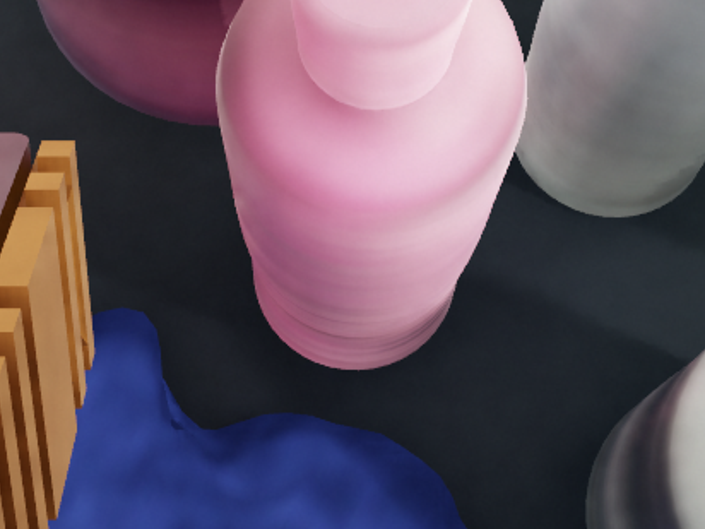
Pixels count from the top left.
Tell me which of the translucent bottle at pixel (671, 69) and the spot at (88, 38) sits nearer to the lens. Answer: The translucent bottle at pixel (671, 69)
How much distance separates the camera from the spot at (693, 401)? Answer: Approx. 6.3 inches
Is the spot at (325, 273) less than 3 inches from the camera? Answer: No
